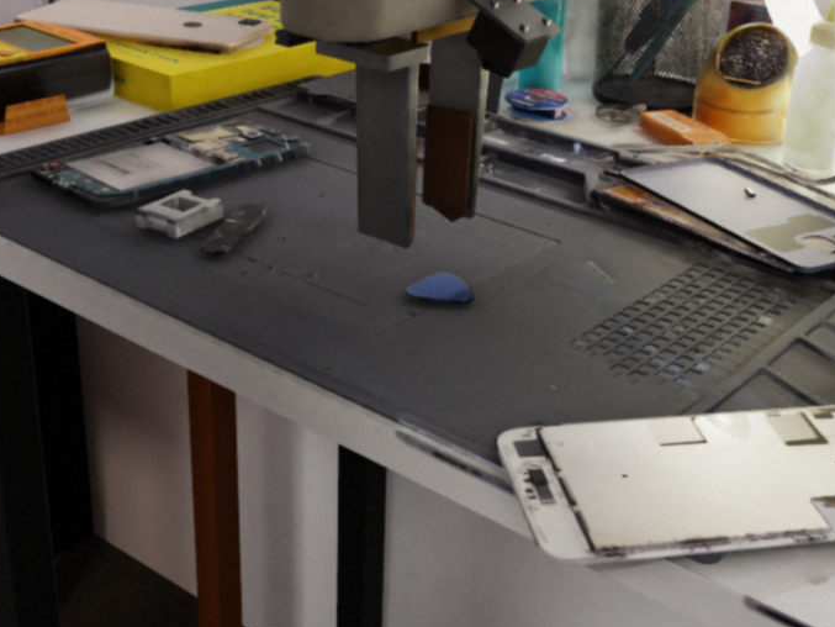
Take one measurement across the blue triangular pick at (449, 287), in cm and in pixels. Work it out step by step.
Actual size ≈ 2.7 cm
Endpoints: (412, 283), (472, 290)
Size in the image = √((472 - 412)² + (290 - 283)²) = 60 px
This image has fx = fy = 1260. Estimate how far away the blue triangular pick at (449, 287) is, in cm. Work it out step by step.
Distance = focal length · actual size / size in the image = 1260 · 2.7 / 60 = 56.7 cm
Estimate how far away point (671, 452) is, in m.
0.439
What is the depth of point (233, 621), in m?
1.252
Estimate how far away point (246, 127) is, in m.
0.737
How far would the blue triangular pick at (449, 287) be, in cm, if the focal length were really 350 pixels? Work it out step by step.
Distance = focal length · actual size / size in the image = 350 · 2.7 / 60 = 15.8 cm
